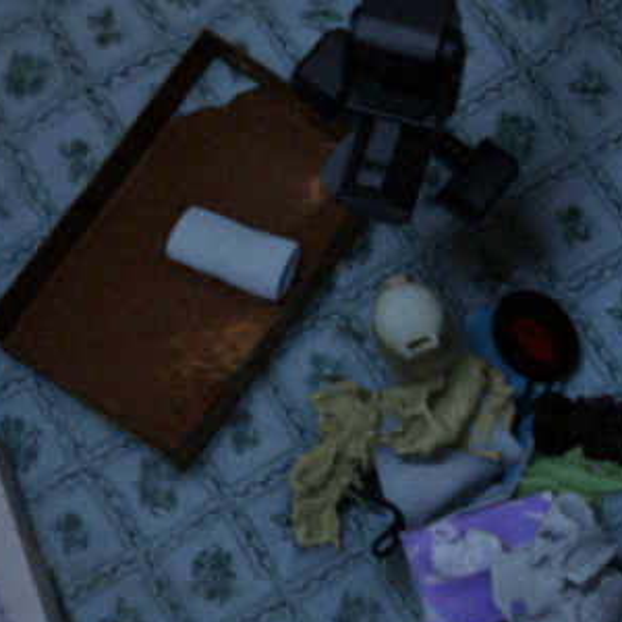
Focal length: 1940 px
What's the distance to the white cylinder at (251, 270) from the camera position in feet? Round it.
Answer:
6 ft or so.
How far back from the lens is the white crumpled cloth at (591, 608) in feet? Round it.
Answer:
The white crumpled cloth at (591, 608) sits about 5 ft away.
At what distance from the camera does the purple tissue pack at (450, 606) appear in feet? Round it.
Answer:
Approximately 5 ft.
